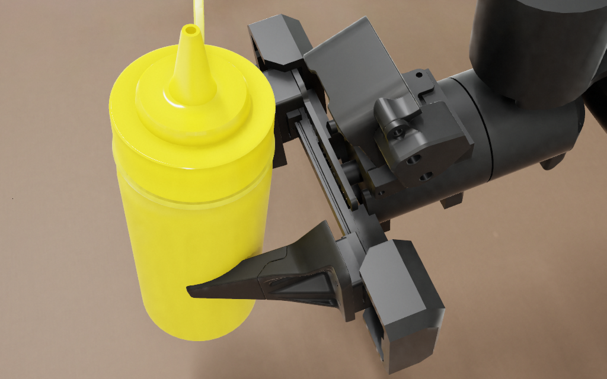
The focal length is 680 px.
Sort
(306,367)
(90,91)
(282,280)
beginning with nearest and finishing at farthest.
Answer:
(282,280), (306,367), (90,91)

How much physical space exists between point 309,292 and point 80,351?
0.21m

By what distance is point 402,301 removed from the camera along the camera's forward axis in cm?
27.2

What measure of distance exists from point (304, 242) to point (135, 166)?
8.8cm

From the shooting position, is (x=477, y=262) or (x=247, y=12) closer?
(x=477, y=262)

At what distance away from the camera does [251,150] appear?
0.25m

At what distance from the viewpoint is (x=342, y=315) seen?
328 millimetres

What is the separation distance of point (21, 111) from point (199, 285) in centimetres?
32.5

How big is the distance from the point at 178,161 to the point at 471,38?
0.15 m

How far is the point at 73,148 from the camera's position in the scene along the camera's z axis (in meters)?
0.54

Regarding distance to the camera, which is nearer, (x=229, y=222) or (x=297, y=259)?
(x=229, y=222)

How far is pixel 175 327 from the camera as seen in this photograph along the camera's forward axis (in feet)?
1.17

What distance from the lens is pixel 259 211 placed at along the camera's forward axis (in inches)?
11.36

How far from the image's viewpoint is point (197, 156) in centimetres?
24.1

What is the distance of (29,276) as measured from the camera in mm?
477

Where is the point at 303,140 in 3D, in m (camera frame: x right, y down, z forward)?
(0.000, -0.025, 0.347)

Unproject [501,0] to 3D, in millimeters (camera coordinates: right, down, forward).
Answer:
(75, -72, 259)
